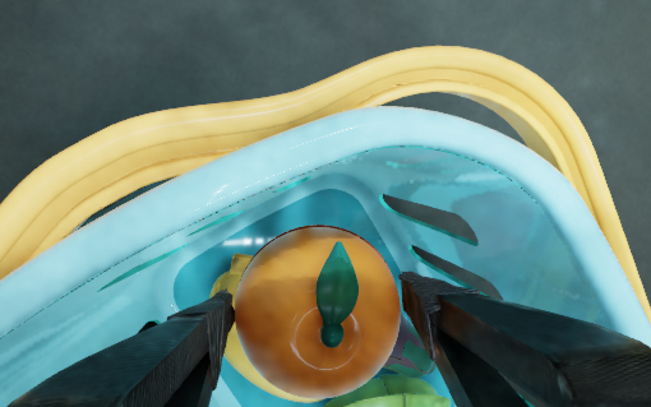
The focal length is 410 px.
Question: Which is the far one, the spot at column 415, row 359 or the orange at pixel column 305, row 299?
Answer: spot at column 415, row 359

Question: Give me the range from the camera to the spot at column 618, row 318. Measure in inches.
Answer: 3.9

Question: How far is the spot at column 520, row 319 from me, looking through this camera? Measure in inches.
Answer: 3.7

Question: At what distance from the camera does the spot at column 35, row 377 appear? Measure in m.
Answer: 0.128

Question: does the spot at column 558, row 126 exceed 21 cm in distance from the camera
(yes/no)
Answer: No.

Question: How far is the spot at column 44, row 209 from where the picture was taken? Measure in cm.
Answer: 8.5

